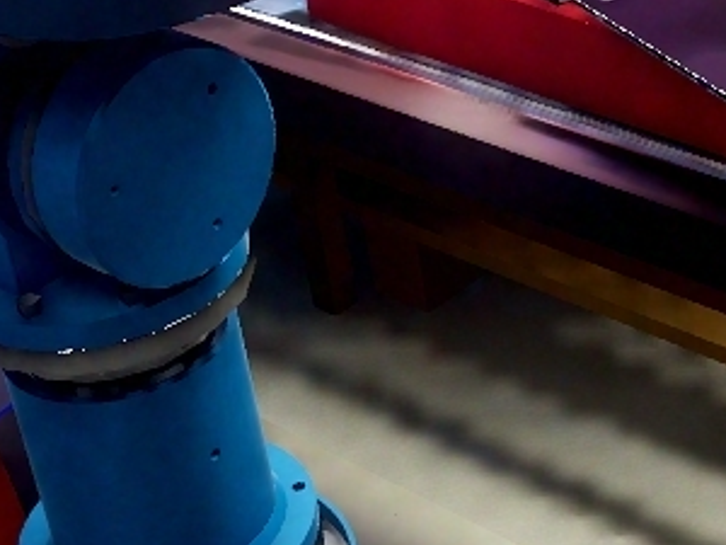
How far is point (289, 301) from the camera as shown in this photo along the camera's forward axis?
2.451 m

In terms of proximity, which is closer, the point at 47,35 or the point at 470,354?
the point at 47,35

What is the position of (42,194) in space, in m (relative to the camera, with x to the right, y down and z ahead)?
(-0.119, -0.029, 0.849)

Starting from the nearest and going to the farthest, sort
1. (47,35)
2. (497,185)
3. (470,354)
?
(47,35) < (497,185) < (470,354)

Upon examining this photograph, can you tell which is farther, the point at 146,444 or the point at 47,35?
the point at 146,444

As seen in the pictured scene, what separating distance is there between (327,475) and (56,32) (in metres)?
1.444

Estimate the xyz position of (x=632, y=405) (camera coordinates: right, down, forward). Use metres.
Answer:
(0.264, 0.130, 2.194)

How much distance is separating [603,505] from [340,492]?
0.257m

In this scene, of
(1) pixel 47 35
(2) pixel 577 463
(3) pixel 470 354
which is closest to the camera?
(1) pixel 47 35

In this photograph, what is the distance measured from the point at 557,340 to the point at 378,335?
193 millimetres

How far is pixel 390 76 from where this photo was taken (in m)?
1.203

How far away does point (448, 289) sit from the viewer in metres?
2.402

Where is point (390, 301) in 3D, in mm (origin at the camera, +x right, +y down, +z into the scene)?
(30, 31, 2420)

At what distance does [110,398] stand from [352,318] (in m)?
1.482

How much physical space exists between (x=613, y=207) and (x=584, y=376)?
3.873ft

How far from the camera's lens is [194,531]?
3.161ft

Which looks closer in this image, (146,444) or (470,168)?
(146,444)

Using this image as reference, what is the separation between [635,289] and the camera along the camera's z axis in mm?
2167

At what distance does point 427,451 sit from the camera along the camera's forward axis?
7.163 feet

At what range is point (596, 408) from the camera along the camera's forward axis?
2200mm

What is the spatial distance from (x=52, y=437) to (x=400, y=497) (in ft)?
3.959

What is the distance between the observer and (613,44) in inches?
42.91

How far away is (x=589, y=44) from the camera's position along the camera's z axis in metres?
1.103
